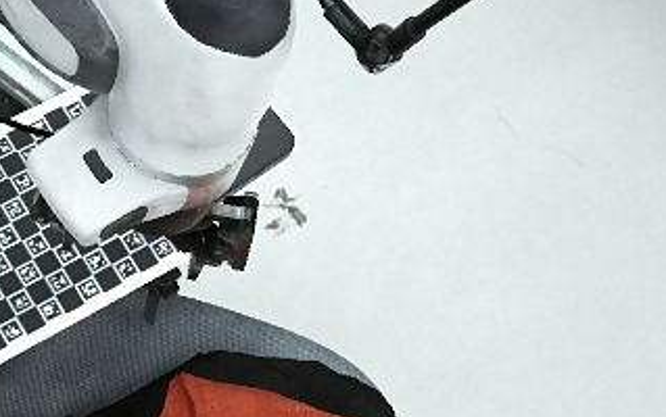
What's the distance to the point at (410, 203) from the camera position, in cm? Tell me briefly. 225 cm from the camera.
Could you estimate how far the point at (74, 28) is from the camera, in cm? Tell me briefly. Somewhere near 68 cm.
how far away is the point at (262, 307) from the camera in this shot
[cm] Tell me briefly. Close to 213 cm.
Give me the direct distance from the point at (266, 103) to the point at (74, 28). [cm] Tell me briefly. About 11 cm apart.
